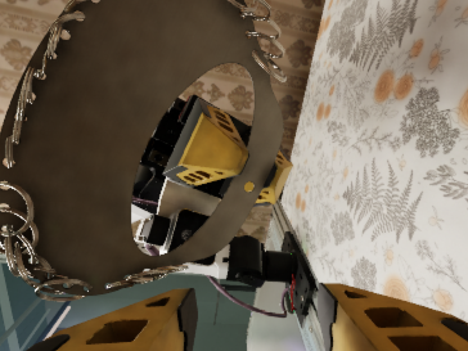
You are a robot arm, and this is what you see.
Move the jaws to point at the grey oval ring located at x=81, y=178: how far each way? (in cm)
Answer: 8.1cm to the left; 2.8cm up.
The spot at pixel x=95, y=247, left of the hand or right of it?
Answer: Left.
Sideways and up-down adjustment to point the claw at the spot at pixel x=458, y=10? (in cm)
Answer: 18.5cm to the right; 12.6cm up.
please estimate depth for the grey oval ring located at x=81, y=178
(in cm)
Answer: ~12.2cm.
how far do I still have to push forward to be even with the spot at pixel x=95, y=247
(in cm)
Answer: ~4.2cm.
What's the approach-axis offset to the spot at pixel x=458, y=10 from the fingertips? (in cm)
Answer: ~20.7cm.
